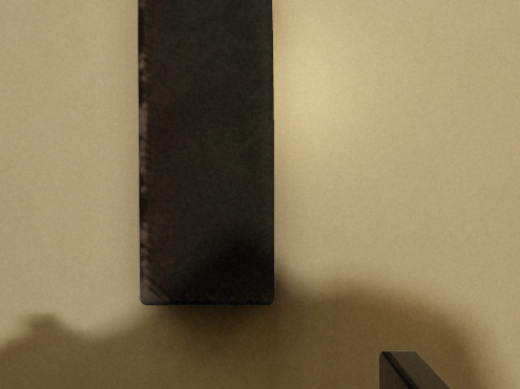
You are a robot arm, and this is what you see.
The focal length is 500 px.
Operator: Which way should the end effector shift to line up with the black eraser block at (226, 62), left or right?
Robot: right
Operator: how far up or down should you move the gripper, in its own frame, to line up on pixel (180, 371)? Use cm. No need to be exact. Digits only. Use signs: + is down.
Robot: 4
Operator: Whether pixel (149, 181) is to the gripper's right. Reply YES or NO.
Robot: NO.
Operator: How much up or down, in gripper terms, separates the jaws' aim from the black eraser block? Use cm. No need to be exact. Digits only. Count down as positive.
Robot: -8
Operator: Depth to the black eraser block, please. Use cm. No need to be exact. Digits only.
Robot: 18
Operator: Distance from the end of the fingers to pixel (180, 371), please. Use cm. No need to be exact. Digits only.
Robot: 11
